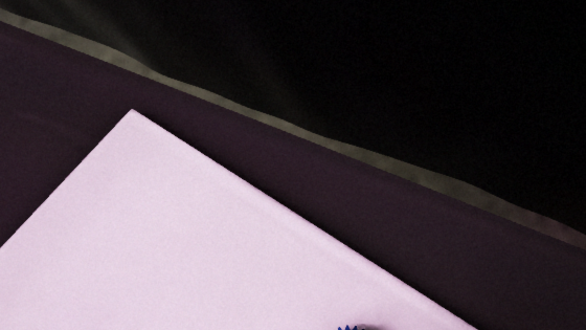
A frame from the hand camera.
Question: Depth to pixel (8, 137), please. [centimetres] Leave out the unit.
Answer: 30.4

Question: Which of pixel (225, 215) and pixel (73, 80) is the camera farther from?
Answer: pixel (73, 80)

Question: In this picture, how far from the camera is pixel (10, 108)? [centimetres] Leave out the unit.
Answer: 31.1

